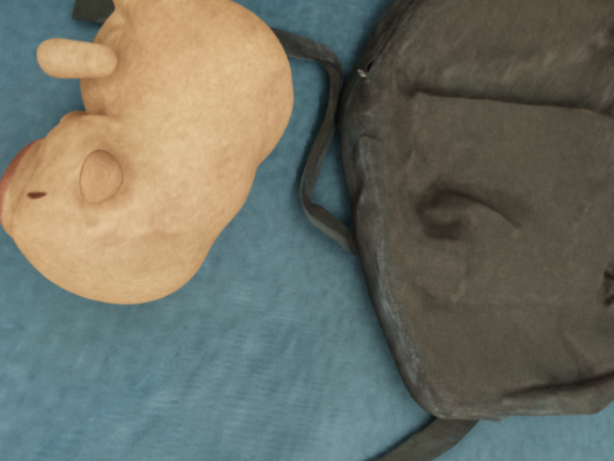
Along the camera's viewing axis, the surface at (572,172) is 39.2 centimeters out.
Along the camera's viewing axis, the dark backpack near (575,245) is 39.2 centimeters out.
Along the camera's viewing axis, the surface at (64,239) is 22.4 centimeters out.
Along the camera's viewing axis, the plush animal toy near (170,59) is 25.1 centimeters out.
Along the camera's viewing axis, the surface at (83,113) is 31.4 centimeters out.
